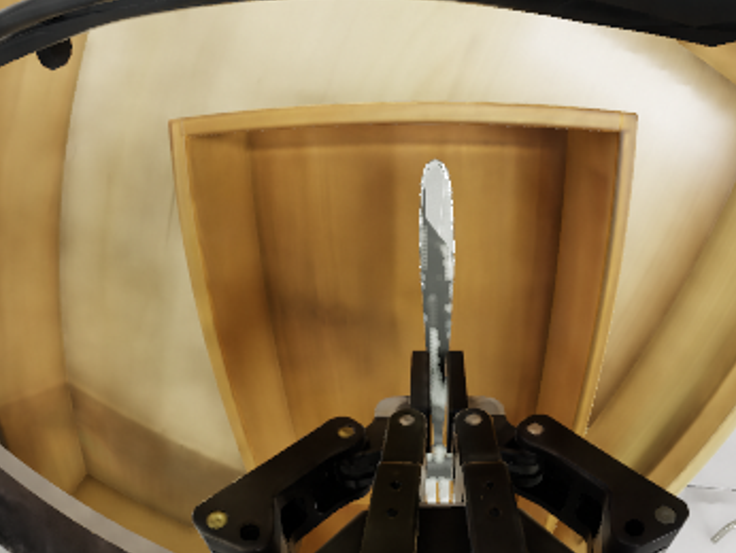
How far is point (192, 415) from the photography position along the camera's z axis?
0.891 ft

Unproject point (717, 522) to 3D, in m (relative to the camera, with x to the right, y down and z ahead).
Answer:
(0.331, 0.256, 0.280)

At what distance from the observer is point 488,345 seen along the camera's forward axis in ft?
0.682

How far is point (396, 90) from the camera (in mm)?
175

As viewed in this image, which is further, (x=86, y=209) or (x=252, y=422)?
(x=86, y=209)

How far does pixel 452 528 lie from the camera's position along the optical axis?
0.304ft

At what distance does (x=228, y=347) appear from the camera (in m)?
0.171

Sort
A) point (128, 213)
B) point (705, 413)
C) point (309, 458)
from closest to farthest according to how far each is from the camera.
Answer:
point (309, 458)
point (705, 413)
point (128, 213)

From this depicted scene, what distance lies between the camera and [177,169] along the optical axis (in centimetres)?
13.6

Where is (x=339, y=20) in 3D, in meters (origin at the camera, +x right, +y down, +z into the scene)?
(-0.016, -0.110, 0.166)

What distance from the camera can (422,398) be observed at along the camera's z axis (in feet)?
0.459

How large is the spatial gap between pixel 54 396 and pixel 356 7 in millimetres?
333

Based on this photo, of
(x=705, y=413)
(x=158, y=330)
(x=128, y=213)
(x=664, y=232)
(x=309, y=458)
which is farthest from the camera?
(x=158, y=330)

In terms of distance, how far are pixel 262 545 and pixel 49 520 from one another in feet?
0.520

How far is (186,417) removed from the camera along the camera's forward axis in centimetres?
27.4

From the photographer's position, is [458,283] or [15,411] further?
[15,411]

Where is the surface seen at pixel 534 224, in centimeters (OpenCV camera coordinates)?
(7.3, -2.3, 18.0)

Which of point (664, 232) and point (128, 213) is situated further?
point (128, 213)

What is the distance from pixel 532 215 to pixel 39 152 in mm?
259

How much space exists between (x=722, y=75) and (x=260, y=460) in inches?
11.65

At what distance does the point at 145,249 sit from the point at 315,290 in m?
0.105

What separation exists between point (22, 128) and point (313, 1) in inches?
6.37

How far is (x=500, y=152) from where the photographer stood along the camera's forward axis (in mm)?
170
